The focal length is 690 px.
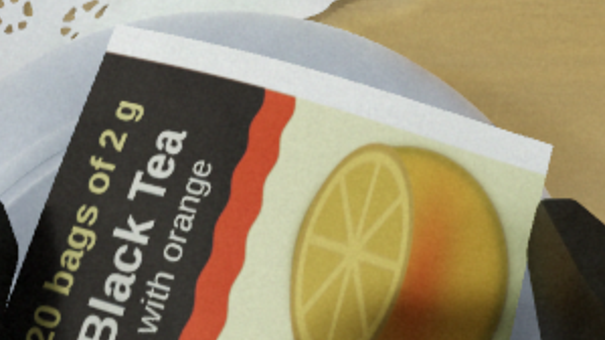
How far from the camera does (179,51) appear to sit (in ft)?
0.322

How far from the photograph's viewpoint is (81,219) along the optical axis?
0.094m

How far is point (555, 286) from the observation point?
0.078 metres

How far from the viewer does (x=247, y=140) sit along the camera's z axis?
0.094 meters

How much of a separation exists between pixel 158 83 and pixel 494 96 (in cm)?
11.8

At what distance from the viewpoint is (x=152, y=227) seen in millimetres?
92

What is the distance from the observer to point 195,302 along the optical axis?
8.9cm

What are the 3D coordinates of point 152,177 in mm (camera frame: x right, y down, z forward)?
(-20, 1, 94)

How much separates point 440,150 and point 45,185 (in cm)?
6.6

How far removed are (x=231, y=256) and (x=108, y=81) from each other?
31 mm

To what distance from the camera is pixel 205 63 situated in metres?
0.098

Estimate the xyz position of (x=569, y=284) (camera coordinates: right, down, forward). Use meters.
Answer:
(0.028, 0.012, 0.074)

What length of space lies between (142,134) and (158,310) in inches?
0.94

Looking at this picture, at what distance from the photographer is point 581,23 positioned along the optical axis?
195 mm

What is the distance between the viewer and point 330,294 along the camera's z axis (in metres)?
0.089

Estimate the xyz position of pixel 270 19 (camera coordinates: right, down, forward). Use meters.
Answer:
(-0.007, -0.031, 0.141)
